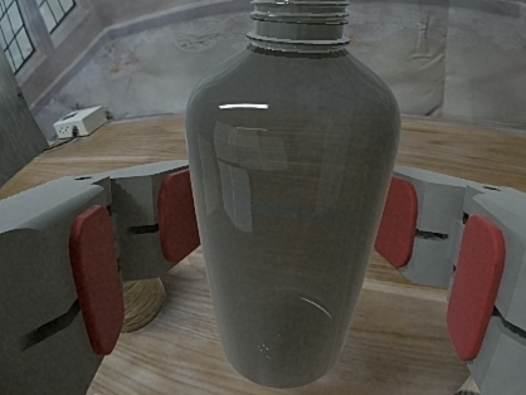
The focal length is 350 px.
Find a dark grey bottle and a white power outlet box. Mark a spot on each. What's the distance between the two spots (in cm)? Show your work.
Dark grey bottle: pixel (296, 206), depth ~ 8.6 cm
White power outlet box: pixel (87, 118), depth ~ 66.8 cm
Difference in the image plane ~ 55.4 cm
Depth difference = 66.8 - 8.6 = 58.2 cm
Total distance = sqrt(difference in the image plane**2 + depth difference**2) = sqrt(55.4**2 + 58.2**2) = 80.4 cm
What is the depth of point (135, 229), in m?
0.105
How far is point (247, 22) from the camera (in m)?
0.464
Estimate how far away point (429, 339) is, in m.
0.234
